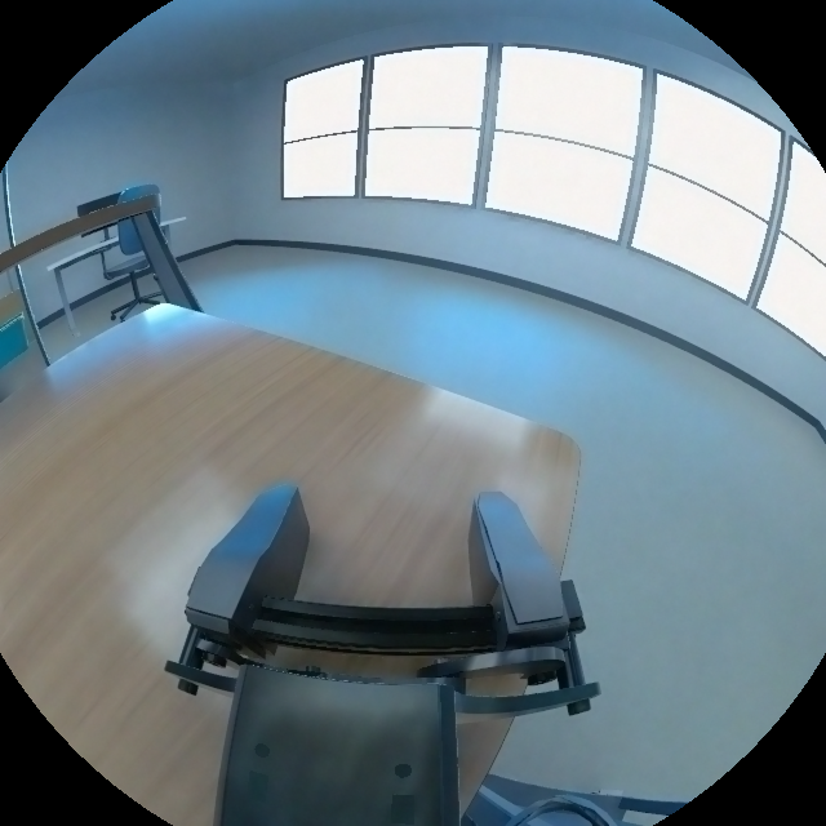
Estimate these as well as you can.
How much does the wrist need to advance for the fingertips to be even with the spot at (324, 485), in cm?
2.0 cm
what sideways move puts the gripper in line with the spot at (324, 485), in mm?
left: 26 mm
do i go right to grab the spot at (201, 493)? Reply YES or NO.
NO
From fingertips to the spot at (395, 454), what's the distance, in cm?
4.2 cm
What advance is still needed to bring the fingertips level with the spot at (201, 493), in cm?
0.8 cm
